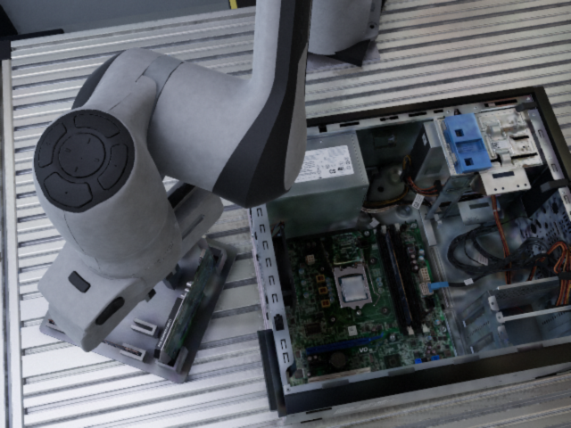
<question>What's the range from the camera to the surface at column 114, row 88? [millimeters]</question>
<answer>454 millimetres</answer>
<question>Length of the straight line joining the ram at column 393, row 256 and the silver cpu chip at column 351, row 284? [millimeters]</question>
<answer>72 millimetres</answer>
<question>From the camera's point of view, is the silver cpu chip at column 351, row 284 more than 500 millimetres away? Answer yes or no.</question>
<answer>Yes</answer>
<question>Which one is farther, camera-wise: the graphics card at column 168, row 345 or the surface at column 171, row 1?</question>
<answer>The surface at column 171, row 1</answer>
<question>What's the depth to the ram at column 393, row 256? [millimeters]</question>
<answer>875 millimetres</answer>
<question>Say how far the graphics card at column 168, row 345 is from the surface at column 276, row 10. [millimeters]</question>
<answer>491 millimetres</answer>
